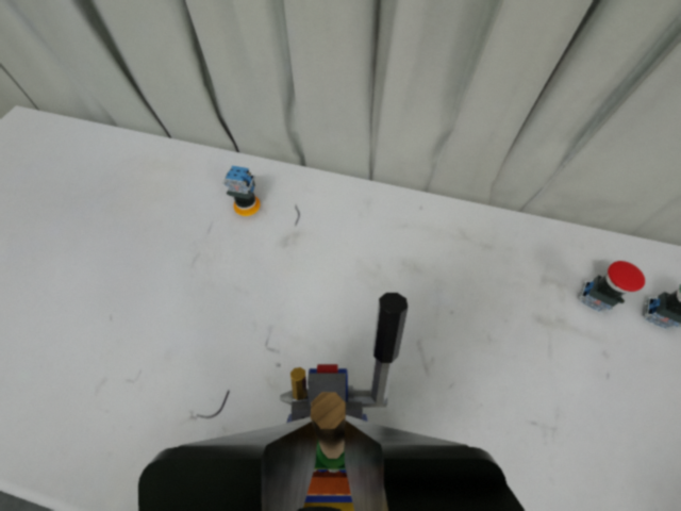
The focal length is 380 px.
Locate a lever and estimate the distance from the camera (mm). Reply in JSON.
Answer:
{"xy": [386, 356], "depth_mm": 267}

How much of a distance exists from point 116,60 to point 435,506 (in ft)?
2.39

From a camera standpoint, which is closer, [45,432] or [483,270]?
[45,432]

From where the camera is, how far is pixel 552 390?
1.498 feet

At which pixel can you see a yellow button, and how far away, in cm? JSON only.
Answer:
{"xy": [242, 184], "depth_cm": 52.7}

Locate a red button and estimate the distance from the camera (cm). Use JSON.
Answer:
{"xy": [615, 284], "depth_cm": 45.4}

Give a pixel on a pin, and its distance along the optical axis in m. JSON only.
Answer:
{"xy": [297, 373], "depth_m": 0.301}

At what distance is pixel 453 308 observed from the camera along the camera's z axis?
511 mm

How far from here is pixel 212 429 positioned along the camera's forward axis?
1.407ft

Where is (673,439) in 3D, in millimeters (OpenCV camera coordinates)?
(379, 209, 430)

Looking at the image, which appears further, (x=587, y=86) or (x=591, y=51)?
(x=587, y=86)

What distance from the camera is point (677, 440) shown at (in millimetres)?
430

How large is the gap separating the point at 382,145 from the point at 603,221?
365mm

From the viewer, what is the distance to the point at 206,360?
0.47 metres

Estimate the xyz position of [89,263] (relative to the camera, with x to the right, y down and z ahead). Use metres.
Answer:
(-0.358, 0.011, 0.539)

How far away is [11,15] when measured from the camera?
1.849 ft

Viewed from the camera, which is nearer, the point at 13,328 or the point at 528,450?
the point at 528,450

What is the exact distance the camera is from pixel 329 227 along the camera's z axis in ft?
1.90

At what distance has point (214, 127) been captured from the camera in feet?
2.11

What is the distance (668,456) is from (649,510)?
0.218 feet

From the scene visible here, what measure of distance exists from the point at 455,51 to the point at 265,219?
1.122 feet
